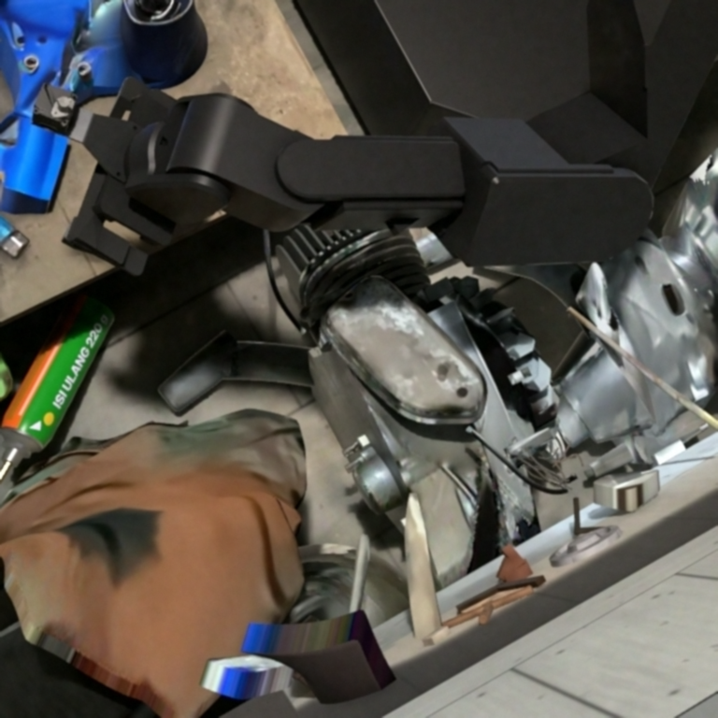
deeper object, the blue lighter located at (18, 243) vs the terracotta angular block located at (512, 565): the blue lighter
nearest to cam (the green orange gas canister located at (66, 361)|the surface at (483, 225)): the surface at (483, 225)
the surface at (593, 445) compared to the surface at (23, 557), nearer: the surface at (23, 557)
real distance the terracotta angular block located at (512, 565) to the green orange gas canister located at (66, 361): 560 millimeters
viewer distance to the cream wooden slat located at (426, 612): 814 millimeters
